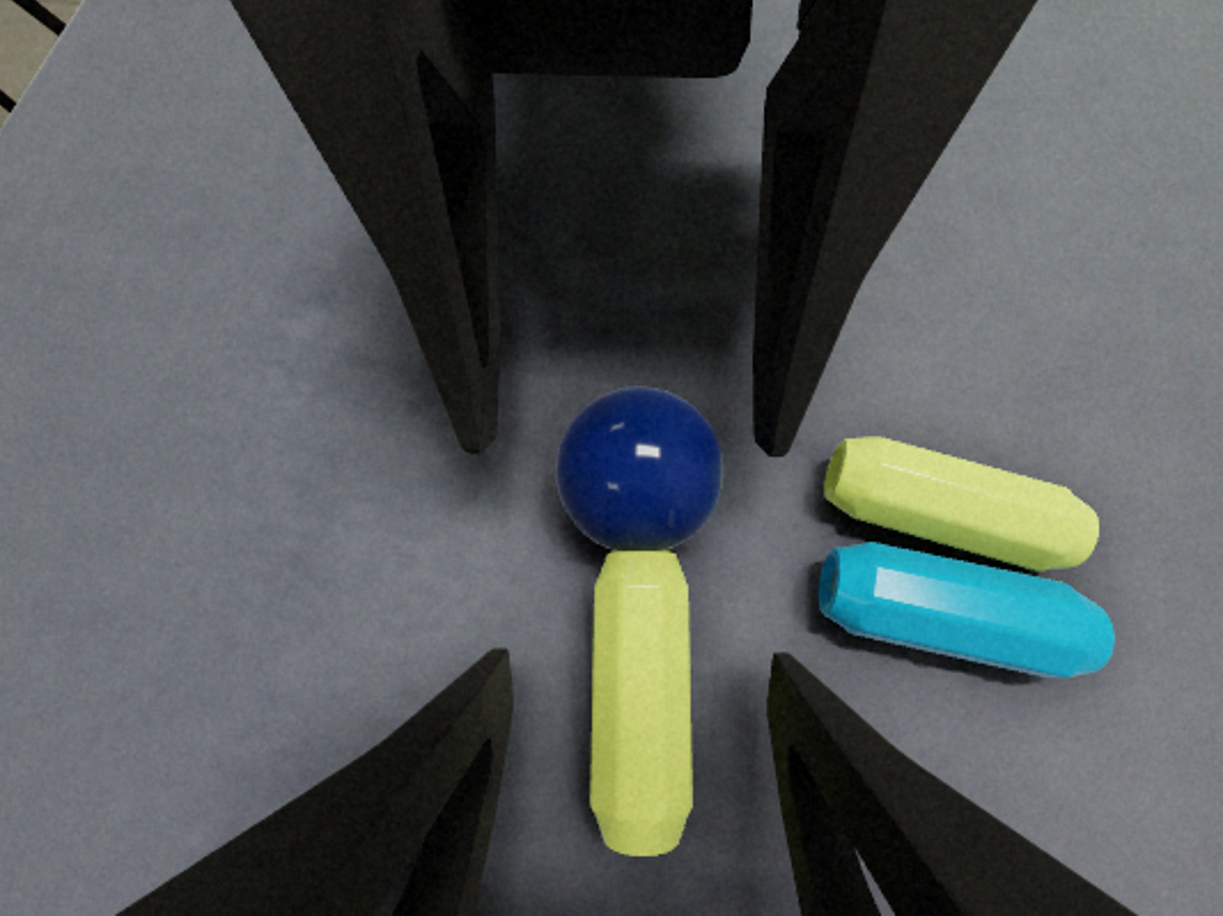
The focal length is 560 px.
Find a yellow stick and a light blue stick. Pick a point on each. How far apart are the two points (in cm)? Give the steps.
Yellow stick: pixel (632, 623), depth ≈ 10.2 cm
Light blue stick: pixel (1022, 609), depth ≈ 10.5 cm
Offset across the image ≈ 7.3 cm
Depth offset = 10.5 - 10.2 = 0.3 cm
Distance = √(offset across the image² + depth offset²) = √(7.3² + 0.3²) = 7.3 cm
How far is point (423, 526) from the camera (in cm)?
13.2
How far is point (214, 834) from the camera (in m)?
0.112
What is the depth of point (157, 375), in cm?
14.6
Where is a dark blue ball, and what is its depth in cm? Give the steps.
Location: (639, 439)
Opposite edges: (555, 468), (722, 468)
Span in the image = 722 - 555 = 167 px
Actual span ≈ 3.2 cm
Depth = focal length · actual span / span in the image = 560 · 3.2 / 167 = 10.7 cm
